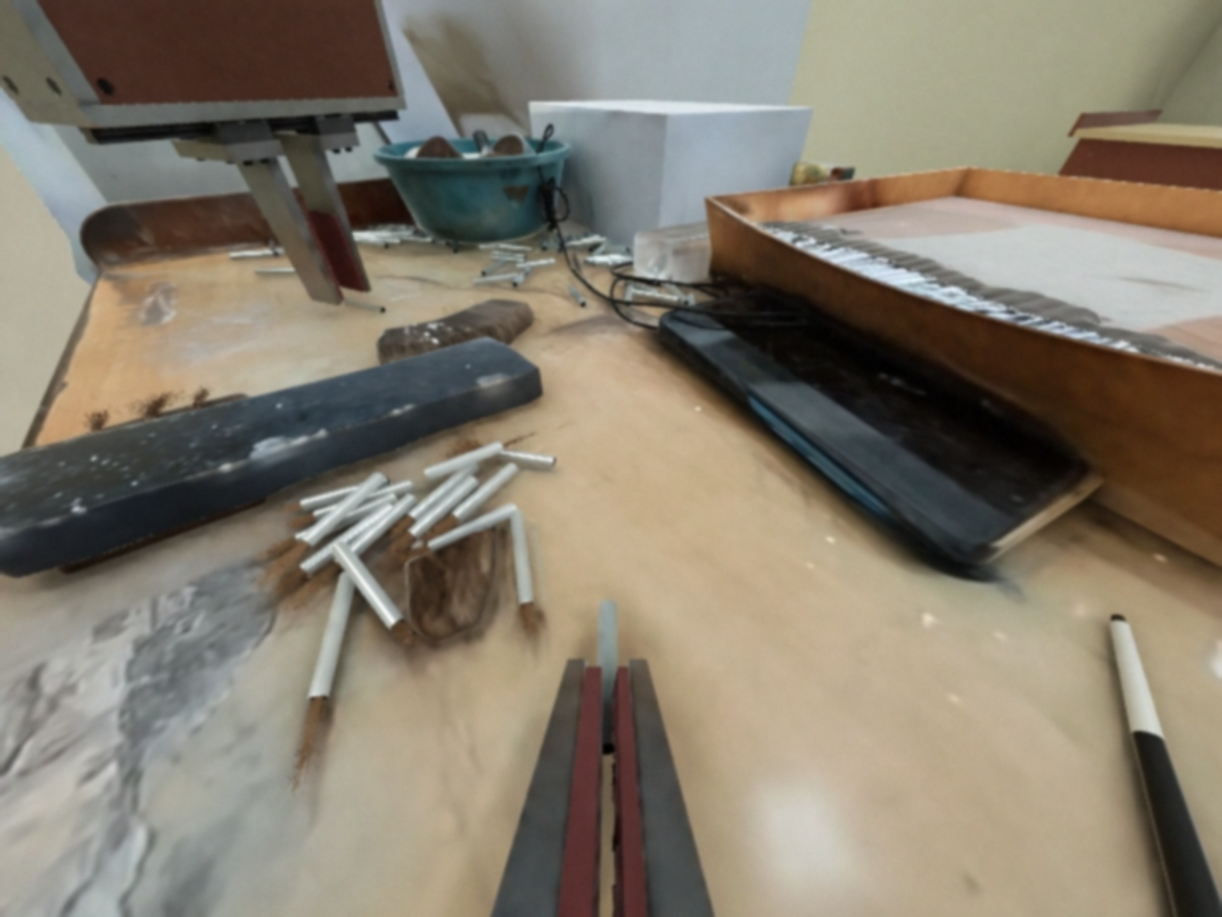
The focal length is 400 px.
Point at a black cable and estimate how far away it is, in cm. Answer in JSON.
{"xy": [551, 218], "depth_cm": 34.5}
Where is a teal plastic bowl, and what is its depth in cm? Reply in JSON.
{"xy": [457, 206], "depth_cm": 32.4}
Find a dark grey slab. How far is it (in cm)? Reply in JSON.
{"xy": [198, 462], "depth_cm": 12.4}
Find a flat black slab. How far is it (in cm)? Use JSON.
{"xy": [834, 382], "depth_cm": 17.6}
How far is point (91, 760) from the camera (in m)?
0.087
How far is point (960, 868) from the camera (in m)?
0.075
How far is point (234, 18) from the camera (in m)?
0.163
